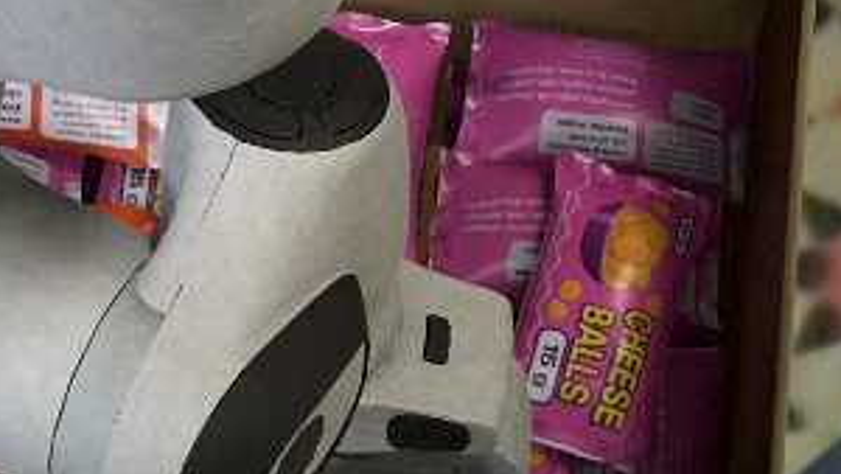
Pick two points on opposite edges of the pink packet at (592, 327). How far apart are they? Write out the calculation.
Actual span ≈ 12.9 cm
Edges: (558, 448), (636, 176)
Span in pixels = √((636 − 558)² + (448 − 176)²) = 283 px
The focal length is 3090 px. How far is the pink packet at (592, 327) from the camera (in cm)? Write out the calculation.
Depth = focal length × actual span / span in pixels = 3090 × 12.9 / 283 = 140.9 cm
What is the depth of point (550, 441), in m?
1.341
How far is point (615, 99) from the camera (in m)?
1.395
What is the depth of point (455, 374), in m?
1.153
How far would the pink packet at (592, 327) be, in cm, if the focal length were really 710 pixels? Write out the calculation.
Depth = focal length × actual span / span in pixels = 710 × 12.9 / 283 = 32.4 cm
